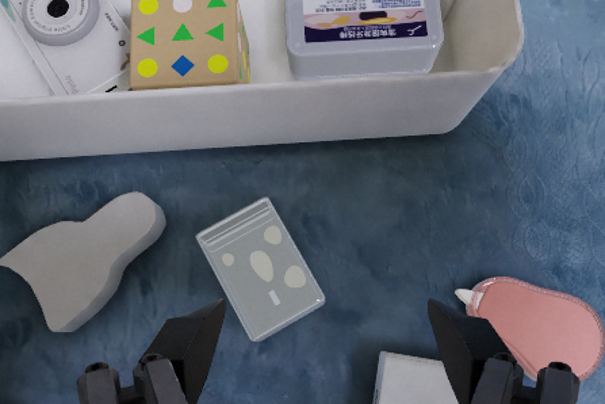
Prompt: Teleop here, how wide is the translucent container @ <265, 281> so I can set the jaws, in cm? Reply in plain English.
Response: A grasp on the translucent container @ <265, 281> requires a jaw opening of about 4.5 centimeters.

Prompt: Along whichever side is longest, how long is the translucent container @ <265, 281>, in cm? Reply in plain English.
Response: The physical length of the translucent container @ <265, 281> comes to roughly 6.7 centimeters.

Prompt: From this vantage point, how far off is the translucent container @ <265, 281>, in cm? Reply in plain English.
Response: The depth of the translucent container @ <265, 281> is 27.0 centimeters.

